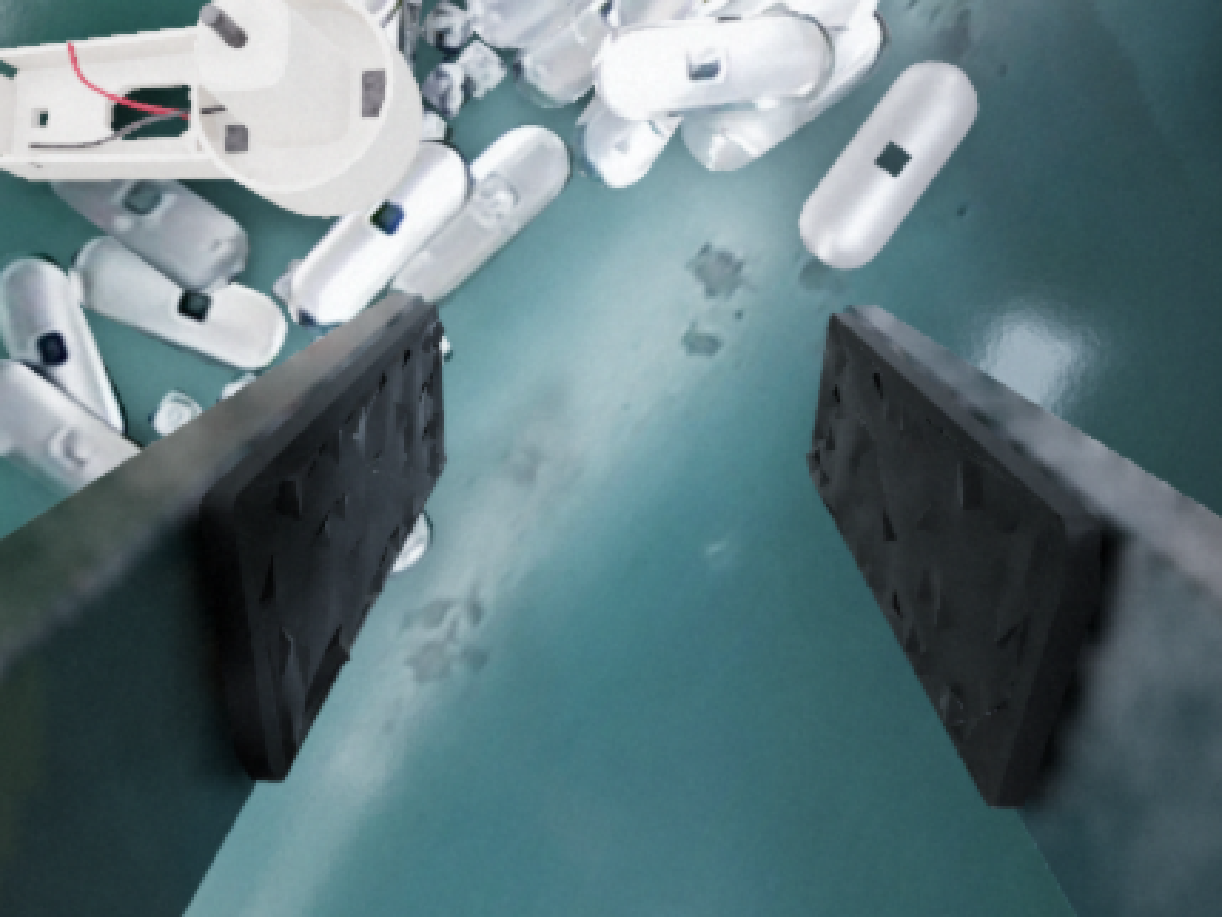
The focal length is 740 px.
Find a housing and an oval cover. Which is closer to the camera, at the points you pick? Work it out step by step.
Housing: pixel (314, 123), depth ~ 14.5 cm
Oval cover: pixel (209, 263), depth ~ 16.6 cm
Depths: 14.5 < 16.6
Closer to the camera: housing
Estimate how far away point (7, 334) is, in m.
0.171
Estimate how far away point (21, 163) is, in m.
0.157
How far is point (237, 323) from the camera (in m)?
0.168
